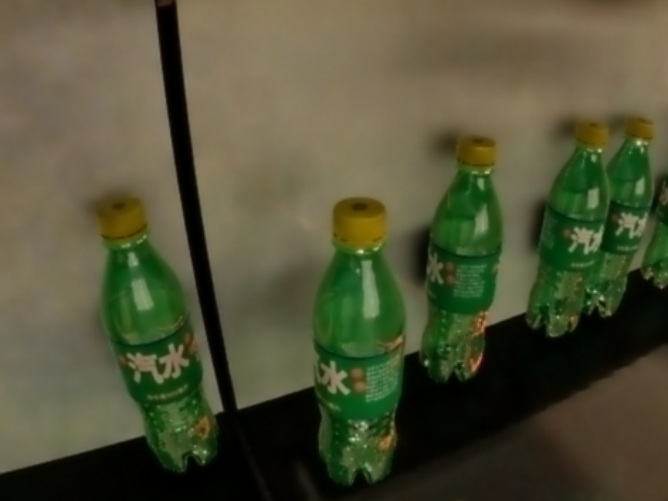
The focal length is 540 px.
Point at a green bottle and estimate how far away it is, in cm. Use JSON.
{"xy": [360, 283], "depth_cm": 30.5}
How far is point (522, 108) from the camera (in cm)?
43.9
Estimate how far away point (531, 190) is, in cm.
49.6
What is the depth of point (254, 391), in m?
0.474
